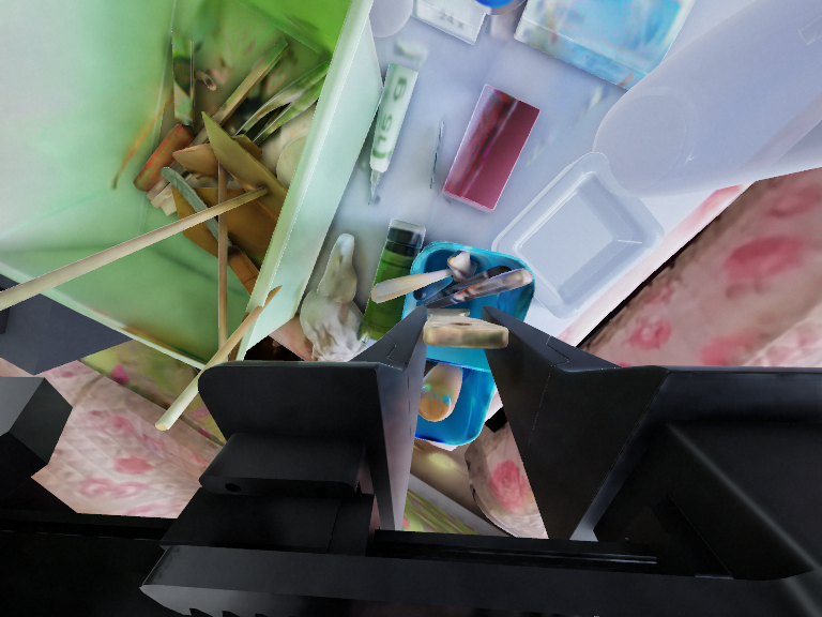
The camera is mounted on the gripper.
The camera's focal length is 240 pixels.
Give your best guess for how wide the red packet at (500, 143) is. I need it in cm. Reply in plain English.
The estimated width of the red packet at (500, 143) is 5.5 centimetres.
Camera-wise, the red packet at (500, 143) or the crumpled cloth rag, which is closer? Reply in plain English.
Of the crumpled cloth rag and the red packet at (500, 143), the one nearer the lens is the red packet.
